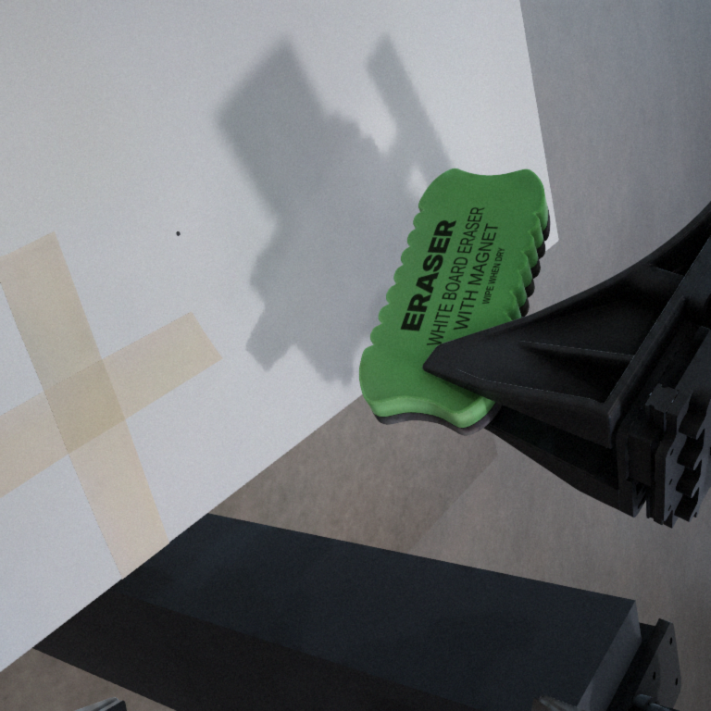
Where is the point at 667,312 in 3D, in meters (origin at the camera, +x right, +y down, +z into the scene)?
(0.102, -0.014, 0.276)

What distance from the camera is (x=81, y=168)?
298mm

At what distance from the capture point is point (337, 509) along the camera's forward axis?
1.58 m

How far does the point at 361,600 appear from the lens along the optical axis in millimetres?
713

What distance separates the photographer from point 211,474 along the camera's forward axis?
0.35 m

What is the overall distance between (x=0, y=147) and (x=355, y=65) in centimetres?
20.0

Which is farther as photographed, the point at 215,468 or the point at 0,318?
the point at 215,468

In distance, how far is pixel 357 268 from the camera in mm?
423

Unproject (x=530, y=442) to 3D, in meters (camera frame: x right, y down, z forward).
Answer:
(0.065, 0.033, 0.313)

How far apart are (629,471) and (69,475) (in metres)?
0.19

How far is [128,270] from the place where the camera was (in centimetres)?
31.5

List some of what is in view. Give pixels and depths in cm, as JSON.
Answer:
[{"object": "green eraser", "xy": [488, 251], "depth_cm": 34.6}]

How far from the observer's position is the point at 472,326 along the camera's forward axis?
0.33 meters

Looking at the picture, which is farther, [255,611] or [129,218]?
[255,611]

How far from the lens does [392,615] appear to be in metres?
0.69

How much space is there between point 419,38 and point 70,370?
0.28 m

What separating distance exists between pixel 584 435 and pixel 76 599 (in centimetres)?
18.7

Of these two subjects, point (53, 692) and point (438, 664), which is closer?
point (438, 664)
